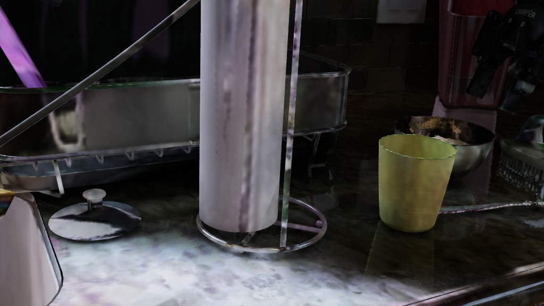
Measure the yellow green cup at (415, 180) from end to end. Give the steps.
Real size ≈ 10.6 cm
Edge pixels: (412, 232), (418, 134)
Size in pixels = √((418 − 412)² + (232 − 134)²) = 98 px
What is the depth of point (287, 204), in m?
0.526
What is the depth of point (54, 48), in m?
0.814
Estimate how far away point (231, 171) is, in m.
0.540
